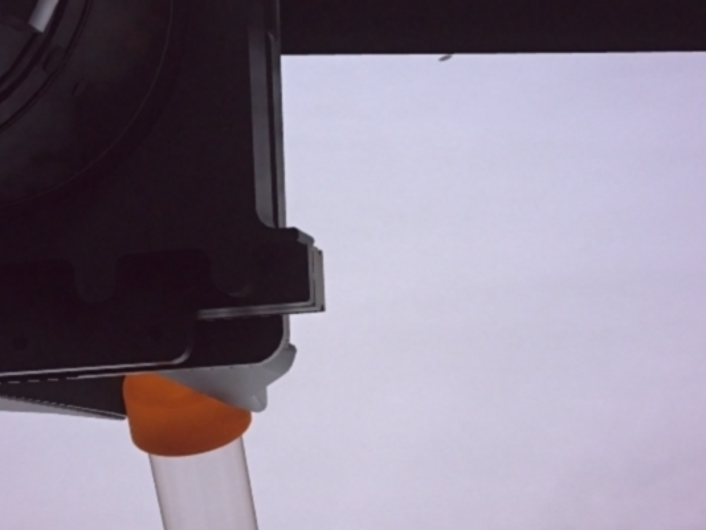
<question>Is it the point at (680, 163) or the point at (145, 512) that's farther from the camera?</question>
<answer>the point at (680, 163)</answer>
<question>Depth-wise, which is further back, the point at (129, 69) or the point at (380, 223)?</question>
<answer>the point at (380, 223)</answer>
<question>What's the depth of the point at (692, 309) in this frame? In inches, please.</question>
<answer>about 40.5 in</answer>
<question>Kindly provide the distance between the point at (692, 309) and the point at (472, 488). In inches, please.</question>
<answer>about 4.8 in</answer>
<question>What is the depth value of the point at (472, 488)? In inches, please.</question>
<answer>about 37.2 in</answer>
<question>What is the Euclidean distance between the point at (533, 284) and the point at (380, 223)? In inches, please.</question>
<answer>about 3.1 in</answer>
